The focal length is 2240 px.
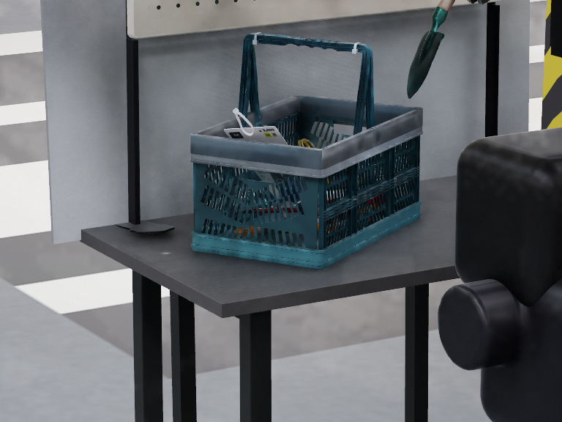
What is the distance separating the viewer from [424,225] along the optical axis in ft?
9.940

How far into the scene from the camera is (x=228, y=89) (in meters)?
3.081

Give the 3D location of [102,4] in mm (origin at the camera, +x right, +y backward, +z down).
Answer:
(-236, -2954, -273)

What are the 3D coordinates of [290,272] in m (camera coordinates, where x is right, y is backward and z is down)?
(0.012, -2.805, 0.078)

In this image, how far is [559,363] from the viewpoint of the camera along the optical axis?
250.7cm

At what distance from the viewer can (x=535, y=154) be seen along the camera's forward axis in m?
2.533

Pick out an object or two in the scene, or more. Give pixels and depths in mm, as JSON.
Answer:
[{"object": "trowel", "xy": [415, 75], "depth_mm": 2982}, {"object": "basket", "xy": [230, 155], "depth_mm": 2840}]

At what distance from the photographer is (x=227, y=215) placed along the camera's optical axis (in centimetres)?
287.0

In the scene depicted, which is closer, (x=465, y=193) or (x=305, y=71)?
(x=465, y=193)

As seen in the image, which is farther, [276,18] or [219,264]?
[276,18]

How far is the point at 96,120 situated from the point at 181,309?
312 mm

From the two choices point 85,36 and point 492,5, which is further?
point 492,5

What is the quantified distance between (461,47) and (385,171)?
0.380m

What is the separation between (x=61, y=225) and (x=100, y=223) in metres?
0.058

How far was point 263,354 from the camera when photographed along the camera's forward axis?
9.011 feet

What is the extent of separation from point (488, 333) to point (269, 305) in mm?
311

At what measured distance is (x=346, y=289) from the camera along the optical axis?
2.762m

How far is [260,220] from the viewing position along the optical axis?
9.914ft
